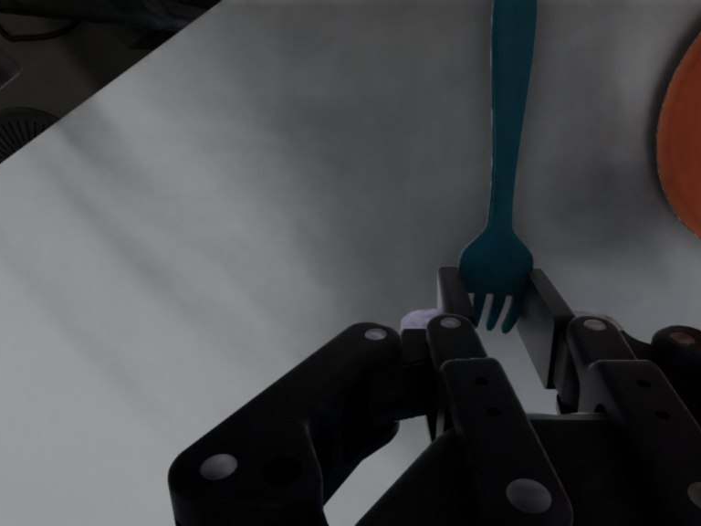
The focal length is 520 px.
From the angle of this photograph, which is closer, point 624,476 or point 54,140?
point 624,476

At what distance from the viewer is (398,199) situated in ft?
0.648

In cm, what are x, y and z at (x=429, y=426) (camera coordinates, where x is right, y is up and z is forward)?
(1.9, -3.9, 12.3)

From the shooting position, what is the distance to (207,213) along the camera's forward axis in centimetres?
20.8

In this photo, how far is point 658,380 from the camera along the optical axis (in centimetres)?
9.2

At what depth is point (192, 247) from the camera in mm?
214

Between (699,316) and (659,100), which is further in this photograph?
(699,316)

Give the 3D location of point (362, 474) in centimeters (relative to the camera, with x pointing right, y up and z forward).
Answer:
(0.6, -10.0, 24.9)

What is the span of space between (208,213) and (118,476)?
14.6 cm

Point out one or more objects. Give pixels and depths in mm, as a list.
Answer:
- blue toy fork [500,249]: 157 mm

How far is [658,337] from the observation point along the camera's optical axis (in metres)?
0.115

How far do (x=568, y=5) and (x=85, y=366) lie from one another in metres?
0.241

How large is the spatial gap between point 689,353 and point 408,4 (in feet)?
0.444

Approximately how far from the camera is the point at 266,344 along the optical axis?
227 mm

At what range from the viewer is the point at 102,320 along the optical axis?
231mm

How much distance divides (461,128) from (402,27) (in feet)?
0.129

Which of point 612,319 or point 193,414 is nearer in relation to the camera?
point 612,319

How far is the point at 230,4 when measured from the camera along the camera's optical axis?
179 mm
